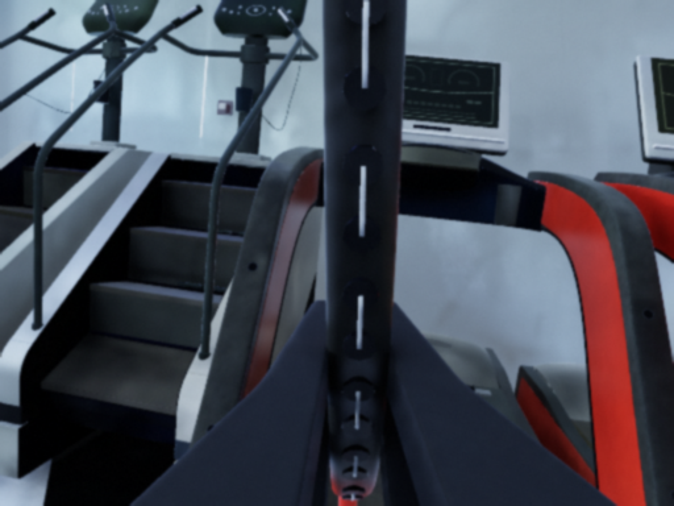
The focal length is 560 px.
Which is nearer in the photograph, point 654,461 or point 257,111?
point 654,461

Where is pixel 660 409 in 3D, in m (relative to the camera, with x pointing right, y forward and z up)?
(0.623, 1.075, -0.301)

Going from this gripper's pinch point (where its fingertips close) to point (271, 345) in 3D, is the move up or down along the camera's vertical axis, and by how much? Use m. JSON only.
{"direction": "down", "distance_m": 0.217}

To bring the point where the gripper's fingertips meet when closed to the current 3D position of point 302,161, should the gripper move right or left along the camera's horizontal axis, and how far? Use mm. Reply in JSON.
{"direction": "left", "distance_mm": 99}

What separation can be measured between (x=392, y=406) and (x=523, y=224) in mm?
2023

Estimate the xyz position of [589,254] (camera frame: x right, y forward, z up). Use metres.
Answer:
(0.652, 1.442, -0.005)

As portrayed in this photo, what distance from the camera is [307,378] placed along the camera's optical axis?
0.07m

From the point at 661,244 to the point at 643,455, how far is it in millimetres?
622

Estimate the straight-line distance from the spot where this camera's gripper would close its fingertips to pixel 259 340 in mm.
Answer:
1146

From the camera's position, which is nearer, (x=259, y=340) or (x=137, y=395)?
(x=259, y=340)

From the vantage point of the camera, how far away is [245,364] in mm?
1127

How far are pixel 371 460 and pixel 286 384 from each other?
1.45 inches

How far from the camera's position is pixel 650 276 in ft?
3.99

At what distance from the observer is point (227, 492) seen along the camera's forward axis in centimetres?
4.9

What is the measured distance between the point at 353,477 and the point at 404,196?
6.533 ft

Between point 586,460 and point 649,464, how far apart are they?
79.4 cm

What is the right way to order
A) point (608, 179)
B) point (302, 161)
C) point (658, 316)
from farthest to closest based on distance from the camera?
point (608, 179), point (302, 161), point (658, 316)

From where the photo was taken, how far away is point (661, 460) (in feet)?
3.37

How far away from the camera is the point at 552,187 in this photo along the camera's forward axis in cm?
183.0

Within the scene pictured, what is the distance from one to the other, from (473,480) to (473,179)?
200.5cm

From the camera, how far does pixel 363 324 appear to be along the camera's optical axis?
7.5 centimetres

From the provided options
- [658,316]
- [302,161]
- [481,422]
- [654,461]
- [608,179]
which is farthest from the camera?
[608,179]

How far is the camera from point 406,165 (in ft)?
6.46

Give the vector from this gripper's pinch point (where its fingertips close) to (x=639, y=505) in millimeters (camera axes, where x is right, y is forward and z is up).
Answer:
(565, 943, -461)

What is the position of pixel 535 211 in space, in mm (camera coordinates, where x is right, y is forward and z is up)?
(691, 1944, 145)

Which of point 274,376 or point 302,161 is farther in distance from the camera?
point 302,161

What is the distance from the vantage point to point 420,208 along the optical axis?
2063mm
